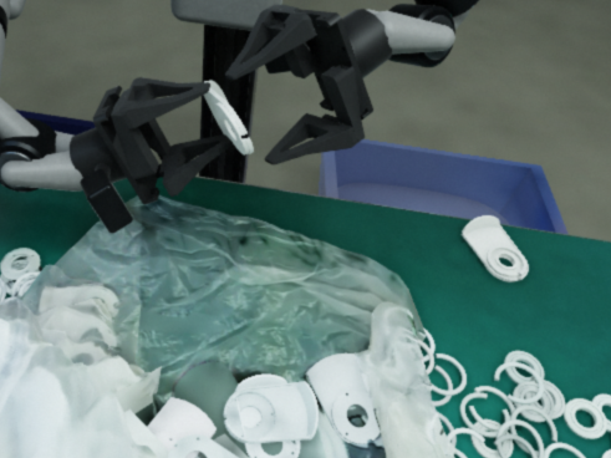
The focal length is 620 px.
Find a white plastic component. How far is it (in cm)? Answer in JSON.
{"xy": [291, 410], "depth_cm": 61.8}
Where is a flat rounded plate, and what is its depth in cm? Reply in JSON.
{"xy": [228, 118], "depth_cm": 51.5}
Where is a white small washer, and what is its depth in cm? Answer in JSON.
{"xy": [580, 432], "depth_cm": 62.4}
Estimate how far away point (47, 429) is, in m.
0.492
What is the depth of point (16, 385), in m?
0.523
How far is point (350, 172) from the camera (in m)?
1.795
